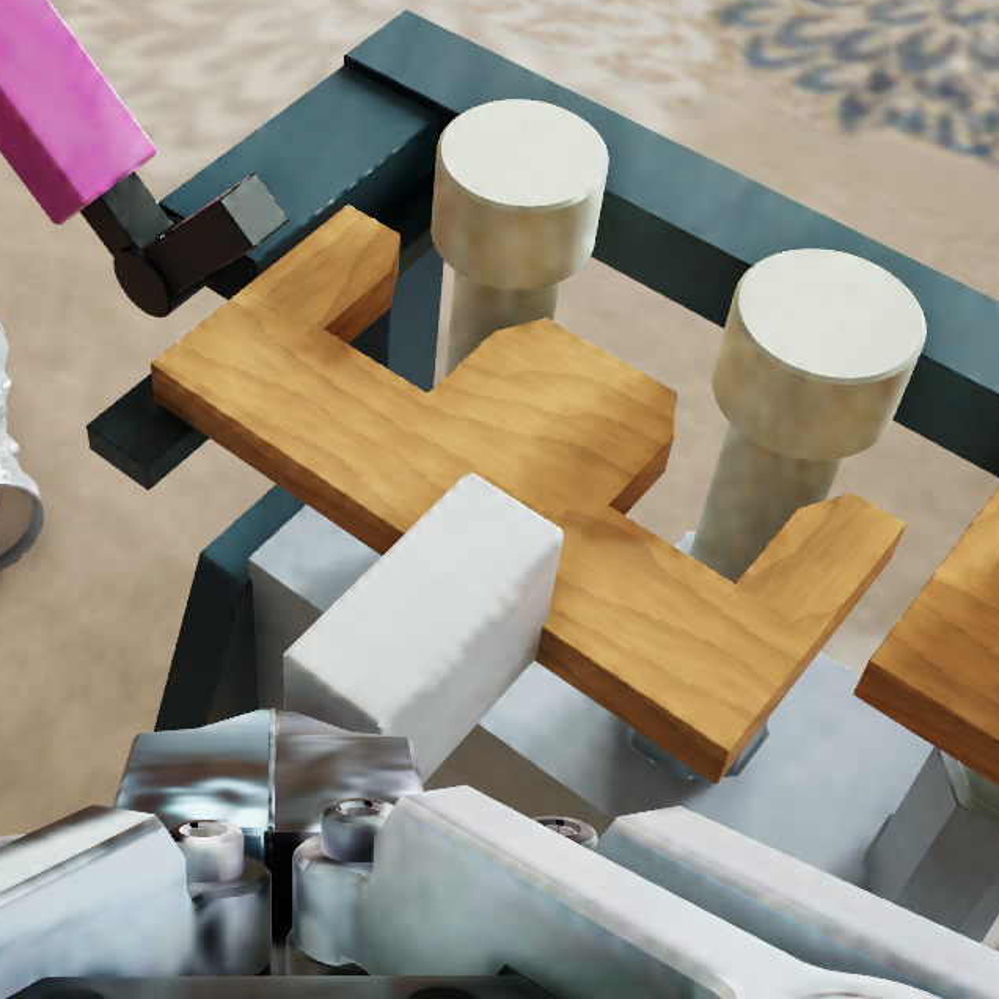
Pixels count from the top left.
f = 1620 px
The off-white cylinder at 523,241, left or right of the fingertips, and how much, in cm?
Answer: 3 cm right
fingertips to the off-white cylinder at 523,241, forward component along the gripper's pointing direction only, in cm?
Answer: 5 cm
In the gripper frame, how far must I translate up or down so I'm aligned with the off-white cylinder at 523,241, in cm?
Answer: 6 cm up
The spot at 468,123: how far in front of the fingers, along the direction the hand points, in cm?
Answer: 5 cm
